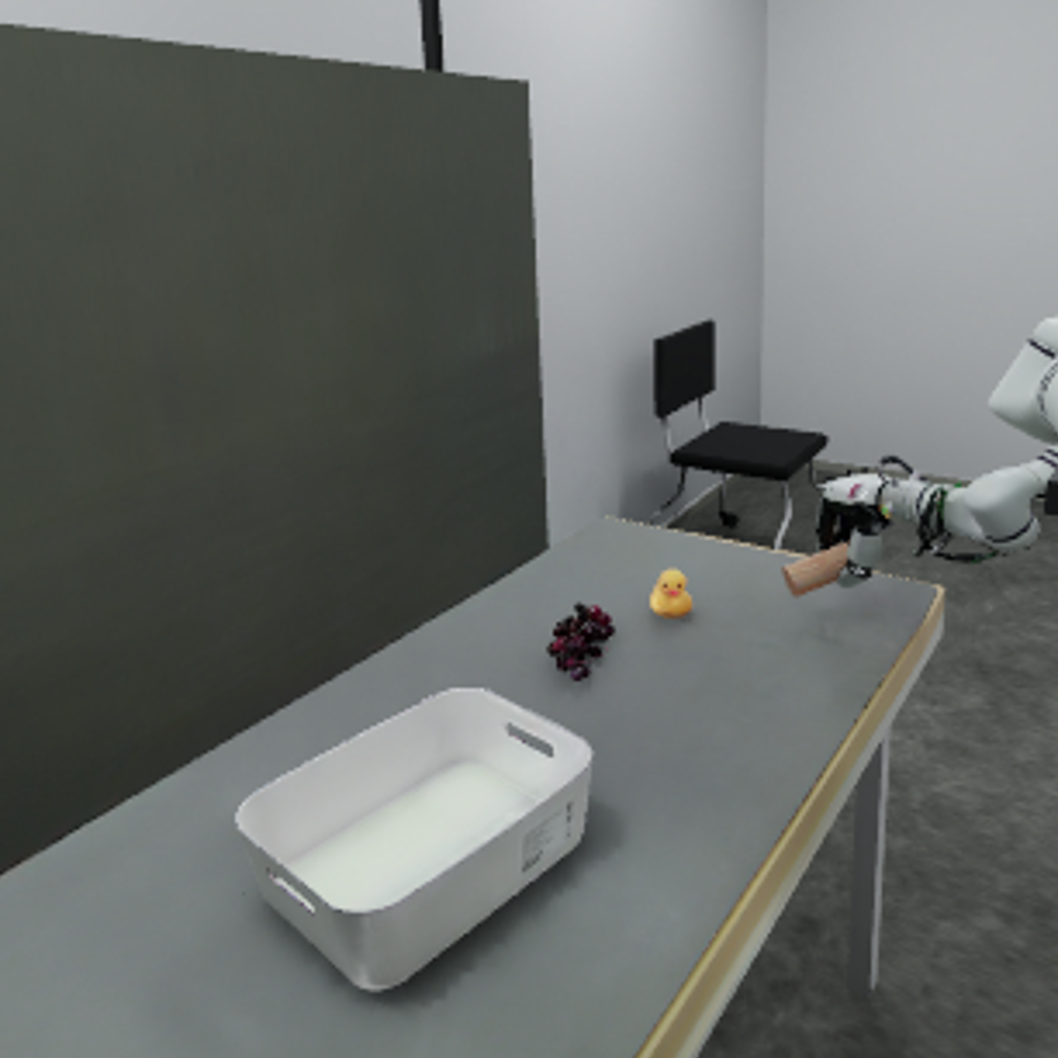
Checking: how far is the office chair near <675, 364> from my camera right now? 3.2 metres
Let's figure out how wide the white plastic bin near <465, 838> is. 0.3 metres
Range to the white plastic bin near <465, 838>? 0.9 metres
